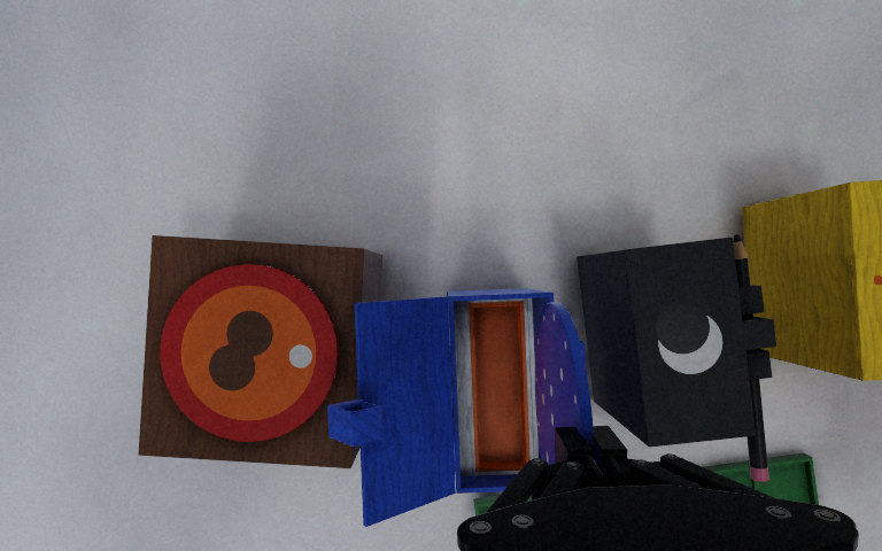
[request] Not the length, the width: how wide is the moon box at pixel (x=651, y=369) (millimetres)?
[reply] 116 millimetres
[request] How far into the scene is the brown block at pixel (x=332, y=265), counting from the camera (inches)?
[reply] 11.4 inches
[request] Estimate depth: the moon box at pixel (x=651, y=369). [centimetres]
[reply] 27.9 centimetres
